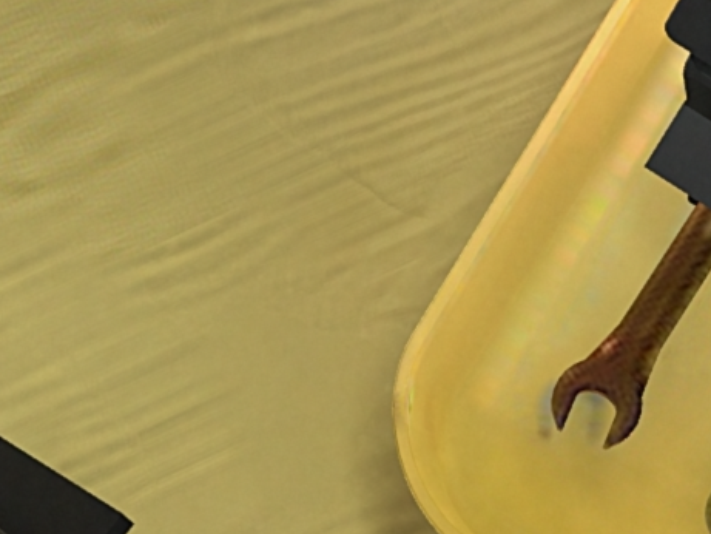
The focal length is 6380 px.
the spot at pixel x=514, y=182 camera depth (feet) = 6
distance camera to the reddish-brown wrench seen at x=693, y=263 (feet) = 6
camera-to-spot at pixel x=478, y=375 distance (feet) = 6
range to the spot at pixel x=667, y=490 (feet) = 6
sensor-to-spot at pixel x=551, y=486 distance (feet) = 6
